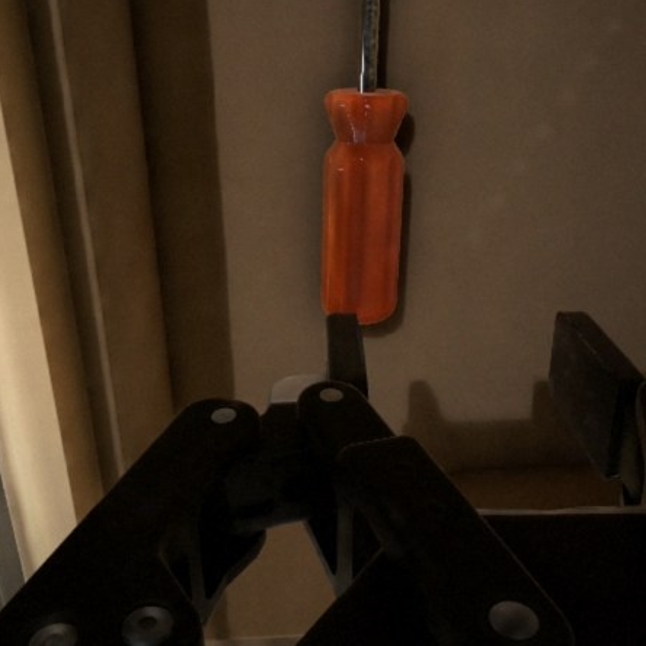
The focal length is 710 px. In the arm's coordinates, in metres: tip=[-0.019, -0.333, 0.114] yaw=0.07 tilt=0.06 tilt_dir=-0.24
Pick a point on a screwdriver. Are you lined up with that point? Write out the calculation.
Screwdriver: at (351, 233)
Where the gripper would land: (389, 222)
Gap right in the picture ≈ -0.014 m
Gap up in the picture ≈ -0.003 m
Picture right, in the arm's axes = (cos(yaw), sin(yaw)) = (cos(0.07), sin(0.07)) = (0.998, 0.070)
Picture up, in the arm's axes = (-sin(yaw), cos(yaw)) = (-0.070, 0.998)
Move = gap right × picture right + gap up × picture up = -0.014 × (0.998, 0.070) + (-0.003) × (-0.070, 0.998) = (-0.014, -0.004) m
Goal = tip + move = (-0.019, -0.333) + (-0.014, -0.004) = (-0.033, -0.337) m
Length of the move = √((-0.014)² + (-0.004)²) = 0.015 m
Lined up (within 0.02 m)? 0.015 < 0.02, so yes
